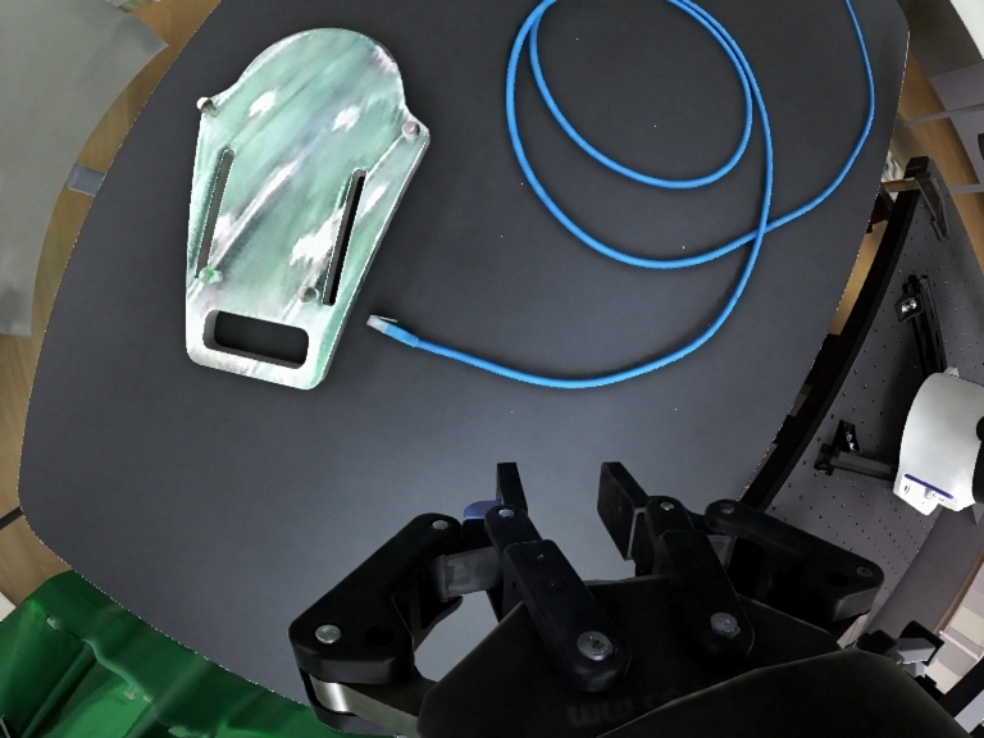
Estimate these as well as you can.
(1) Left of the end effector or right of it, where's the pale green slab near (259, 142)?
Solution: left
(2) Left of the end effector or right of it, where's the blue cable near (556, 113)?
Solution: right
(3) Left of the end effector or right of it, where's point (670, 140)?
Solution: right
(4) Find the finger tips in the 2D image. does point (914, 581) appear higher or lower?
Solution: Lower
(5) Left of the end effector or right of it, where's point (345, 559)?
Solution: left
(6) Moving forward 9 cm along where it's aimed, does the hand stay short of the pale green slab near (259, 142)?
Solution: Yep
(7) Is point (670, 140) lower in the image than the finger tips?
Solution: Nope
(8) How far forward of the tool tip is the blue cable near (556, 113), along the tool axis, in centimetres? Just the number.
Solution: 20
